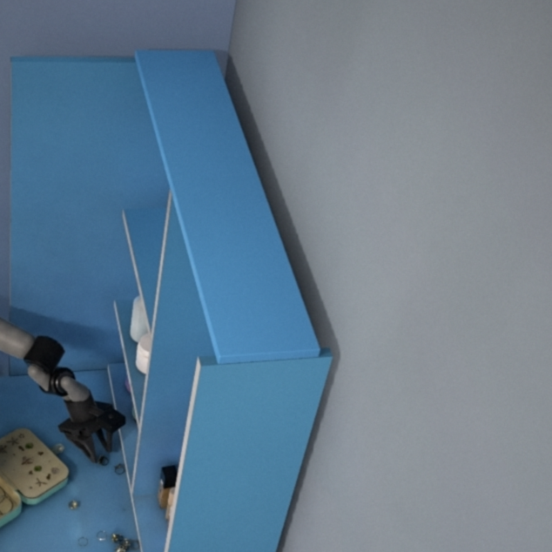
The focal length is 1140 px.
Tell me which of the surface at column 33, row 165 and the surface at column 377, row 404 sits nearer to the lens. the surface at column 377, row 404
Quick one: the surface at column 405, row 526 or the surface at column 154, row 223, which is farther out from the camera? the surface at column 154, row 223
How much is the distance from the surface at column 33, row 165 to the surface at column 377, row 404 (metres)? ~0.94 m
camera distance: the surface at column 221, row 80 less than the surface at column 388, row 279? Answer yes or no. no
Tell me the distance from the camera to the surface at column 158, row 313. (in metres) ~1.91 m
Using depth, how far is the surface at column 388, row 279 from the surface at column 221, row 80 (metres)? ~0.71 m
